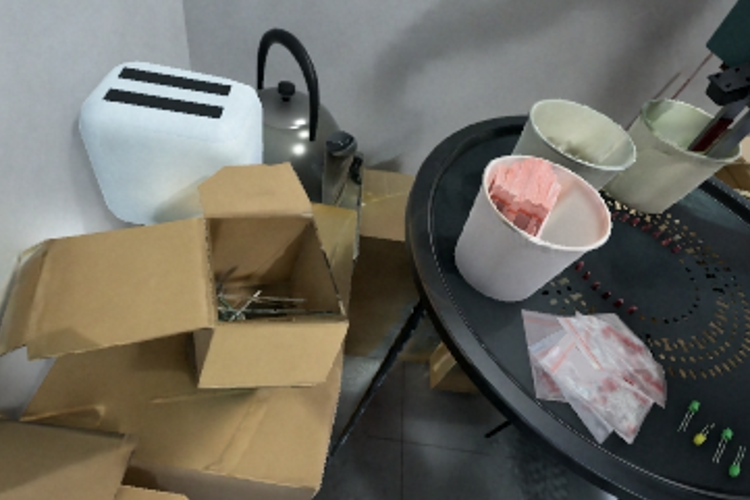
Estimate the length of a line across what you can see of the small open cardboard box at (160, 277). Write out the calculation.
True span ≈ 25.0 cm
Edge pixels: (14, 280), (331, 274)
Span in pixels = √((331 − 14)² + (280 − 274)²) = 317 px
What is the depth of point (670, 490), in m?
0.292
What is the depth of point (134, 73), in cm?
42.7
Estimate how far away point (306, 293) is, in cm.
42.5
